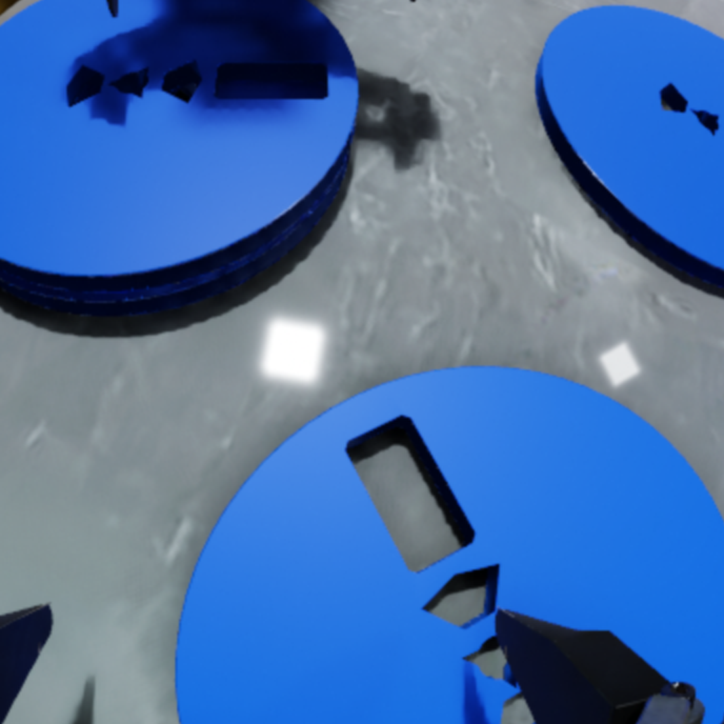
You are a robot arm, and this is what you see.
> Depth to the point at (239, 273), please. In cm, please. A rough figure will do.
21 cm
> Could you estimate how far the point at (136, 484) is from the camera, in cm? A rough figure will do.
18 cm
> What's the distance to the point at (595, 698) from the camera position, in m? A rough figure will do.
0.09 m
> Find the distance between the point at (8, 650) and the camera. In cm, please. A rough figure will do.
10 cm
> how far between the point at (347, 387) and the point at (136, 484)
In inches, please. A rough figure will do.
3 in
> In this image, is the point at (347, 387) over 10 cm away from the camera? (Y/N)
Y
